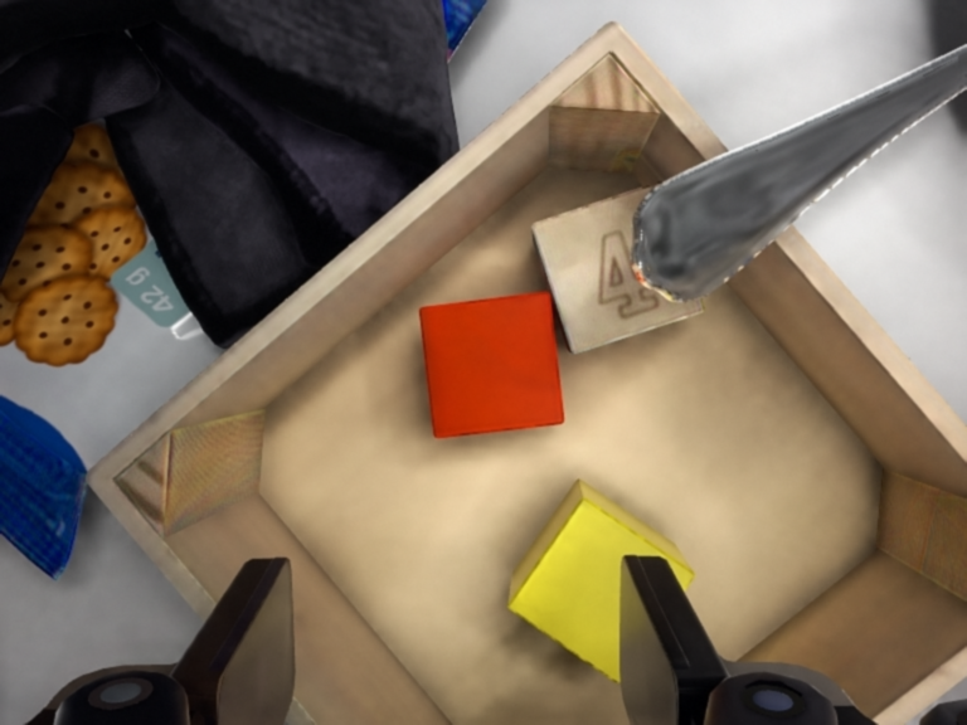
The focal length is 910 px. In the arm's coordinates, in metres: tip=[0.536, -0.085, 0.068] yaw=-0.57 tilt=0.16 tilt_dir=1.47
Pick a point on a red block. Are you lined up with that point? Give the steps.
Red block: at (515, 359)
Spot straight below the gripper: (493, 507)
Offset right in the image ≈ 0.007 m
Offset up in the image ≈ 0.038 m
Image right, in the arm's axes = (cos(yaw), sin(yaw)) = (cos(-0.57), sin(-0.57)) = (0.842, -0.540)
Image up, in the arm's axes = (-sin(yaw), cos(yaw)) = (0.540, 0.842)
Move = offset right × image right + offset up × image up = 0.007 × (0.842, -0.540) + 0.038 × (0.540, 0.842) = (0.026, 0.028) m
New position = tip + move = (0.536, -0.085) + (0.026, 0.028) = (0.562, -0.057) m
Distance to move = √(0.026² + 0.028²) = 0.038 m
Lined up (within 0.02 m)? 0.038 ≥ 0.02, so no
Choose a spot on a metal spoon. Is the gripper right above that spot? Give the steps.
Metal spoon: at (766, 183)
Spot straight below the gripper: (493, 507)
Offset right in the image ≈ 0.049 m
Offset up in the image ≈ 0.068 m
Image right, in the arm's axes = (cos(yaw), sin(yaw)) = (cos(-0.57), sin(-0.57)) = (0.842, -0.540)
Image up, in the arm's axes = (-sin(yaw), cos(yaw)) = (0.540, 0.842)
Move = offset right × image right + offset up × image up = 0.049 × (0.842, -0.540) + 0.068 × (0.540, 0.842) = (0.078, 0.031) m
New position = tip + move = (0.536, -0.085) + (0.078, 0.031) = (0.614, -0.054) m
Distance to move = √(0.078² + 0.031²) = 0.084 m
Lined up (within 0.02 m)? 0.084 ≥ 0.02, so no
